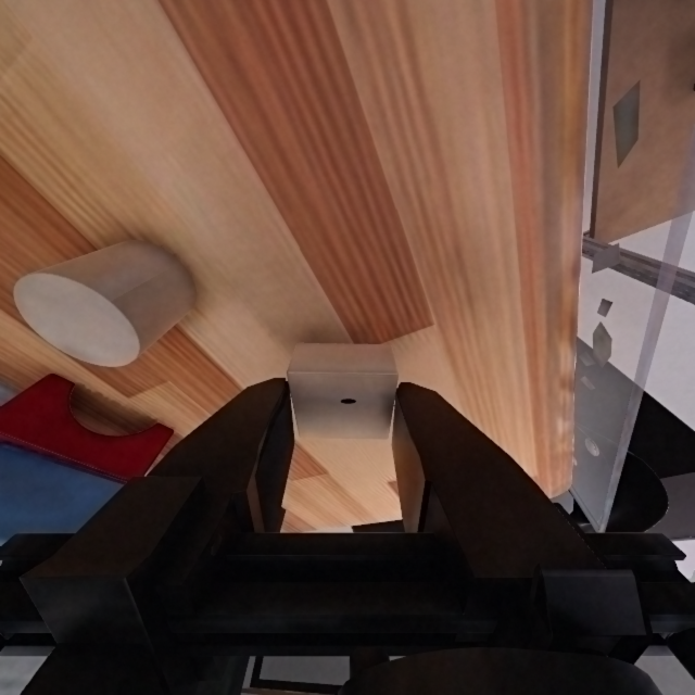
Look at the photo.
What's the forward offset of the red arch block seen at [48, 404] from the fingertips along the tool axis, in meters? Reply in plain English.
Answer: The approach-axis offset between the TCP and the red arch block seen at [48, 404] is 0.029 m.
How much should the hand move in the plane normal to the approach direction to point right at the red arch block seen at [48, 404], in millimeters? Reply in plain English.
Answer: Aligning the claw with the red arch block seen at [48, 404] in the gripper's own frame takes 131 mm left and 19 mm down.
